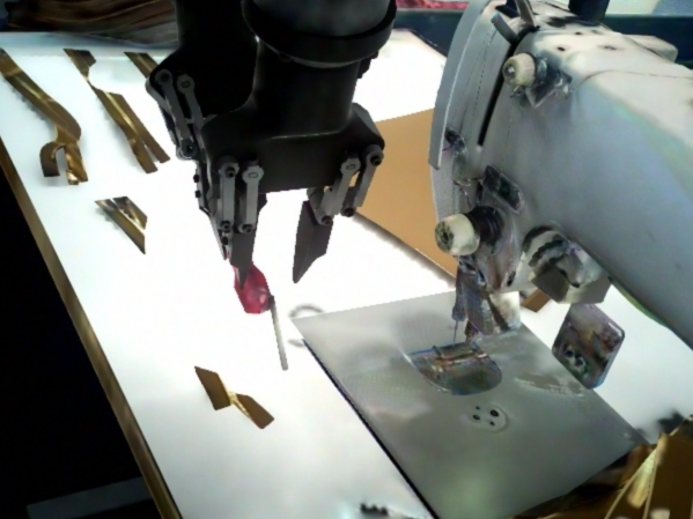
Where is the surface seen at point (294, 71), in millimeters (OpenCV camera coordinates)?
(-23, -84, 406)

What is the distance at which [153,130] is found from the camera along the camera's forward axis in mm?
872

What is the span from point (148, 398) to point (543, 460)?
0.248 metres

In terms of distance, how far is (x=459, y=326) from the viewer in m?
0.678

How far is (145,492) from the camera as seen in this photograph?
1.379m

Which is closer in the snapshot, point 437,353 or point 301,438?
point 301,438

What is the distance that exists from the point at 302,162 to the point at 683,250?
0.616ft

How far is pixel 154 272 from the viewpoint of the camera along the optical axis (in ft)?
2.197

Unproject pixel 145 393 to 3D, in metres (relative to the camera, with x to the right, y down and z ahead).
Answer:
(-0.124, 0.082, 0.557)

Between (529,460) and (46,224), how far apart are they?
0.399m

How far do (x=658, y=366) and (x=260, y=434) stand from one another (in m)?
0.317

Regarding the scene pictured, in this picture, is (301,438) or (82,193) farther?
(82,193)

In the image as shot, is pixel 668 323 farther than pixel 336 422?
No

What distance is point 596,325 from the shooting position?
0.554 metres

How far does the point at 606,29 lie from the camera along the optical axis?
0.522 m

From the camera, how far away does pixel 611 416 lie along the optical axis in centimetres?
61.8

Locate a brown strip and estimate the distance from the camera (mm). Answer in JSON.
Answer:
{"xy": [21, 79], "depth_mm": 911}

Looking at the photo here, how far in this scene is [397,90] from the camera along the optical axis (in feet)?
3.515
